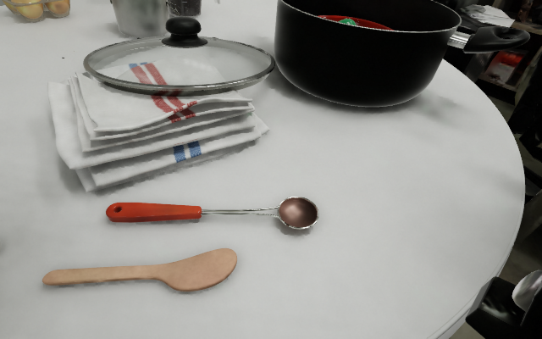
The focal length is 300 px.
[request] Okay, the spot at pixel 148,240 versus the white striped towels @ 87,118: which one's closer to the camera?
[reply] The spot at pixel 148,240.
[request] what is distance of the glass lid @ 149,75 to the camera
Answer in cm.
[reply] Around 32.3 cm.
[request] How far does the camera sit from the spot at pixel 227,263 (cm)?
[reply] Around 21.1 cm.
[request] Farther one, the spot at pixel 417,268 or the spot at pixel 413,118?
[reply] The spot at pixel 413,118.
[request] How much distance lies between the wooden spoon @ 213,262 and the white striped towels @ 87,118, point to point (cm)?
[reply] Around 17.9 cm.
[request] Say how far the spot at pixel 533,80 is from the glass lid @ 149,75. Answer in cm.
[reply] Around 147.9 cm.
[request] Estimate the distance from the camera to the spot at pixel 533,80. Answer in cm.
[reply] Around 118.4 cm.
